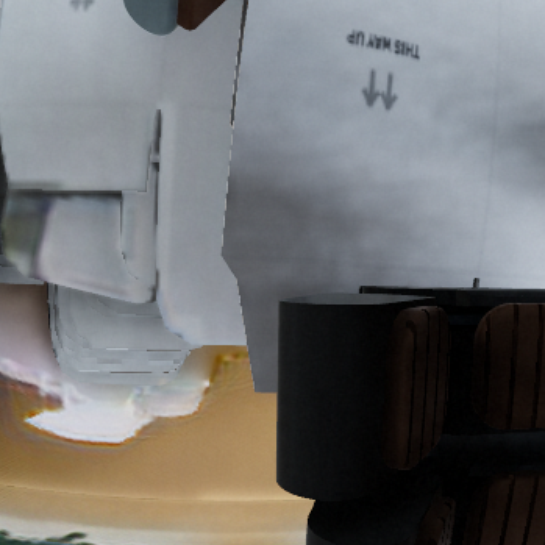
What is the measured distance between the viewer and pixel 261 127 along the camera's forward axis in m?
0.084

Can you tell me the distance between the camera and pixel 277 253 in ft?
0.290

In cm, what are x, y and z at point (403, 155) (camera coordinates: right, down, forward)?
(2.4, -2.2, 9.0)

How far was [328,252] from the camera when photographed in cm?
9.0

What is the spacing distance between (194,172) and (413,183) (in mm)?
72

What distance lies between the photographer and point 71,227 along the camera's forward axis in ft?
0.486

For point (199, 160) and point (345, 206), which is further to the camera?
point (199, 160)

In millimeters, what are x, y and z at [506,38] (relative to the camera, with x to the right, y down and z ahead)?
(49, -50, 91)

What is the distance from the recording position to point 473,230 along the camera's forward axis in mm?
96

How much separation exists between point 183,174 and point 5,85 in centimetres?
6.2

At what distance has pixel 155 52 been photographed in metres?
0.134

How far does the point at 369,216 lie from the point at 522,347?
3.9 cm

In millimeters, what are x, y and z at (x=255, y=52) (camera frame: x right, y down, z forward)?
(-3, -38, 82)

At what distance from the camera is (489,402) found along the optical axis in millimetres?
62

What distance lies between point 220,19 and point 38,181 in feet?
0.234

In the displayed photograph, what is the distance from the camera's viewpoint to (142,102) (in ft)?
0.449

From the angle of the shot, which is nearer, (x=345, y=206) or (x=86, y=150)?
(x=345, y=206)

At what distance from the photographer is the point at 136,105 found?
0.137 m

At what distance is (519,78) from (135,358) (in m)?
0.175

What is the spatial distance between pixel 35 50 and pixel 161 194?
0.193 feet
